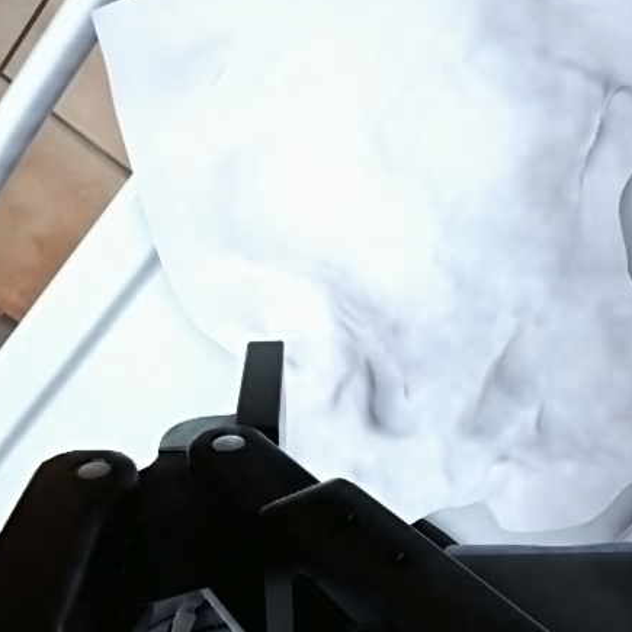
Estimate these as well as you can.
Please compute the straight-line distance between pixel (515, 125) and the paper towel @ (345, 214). 2.3 inches
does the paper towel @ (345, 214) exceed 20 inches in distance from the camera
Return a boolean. false
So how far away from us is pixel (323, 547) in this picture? 3.5 inches
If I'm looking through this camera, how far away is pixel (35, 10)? 43.3 inches
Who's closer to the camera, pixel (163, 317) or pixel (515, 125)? pixel (515, 125)
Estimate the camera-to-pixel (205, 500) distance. 4.5 inches
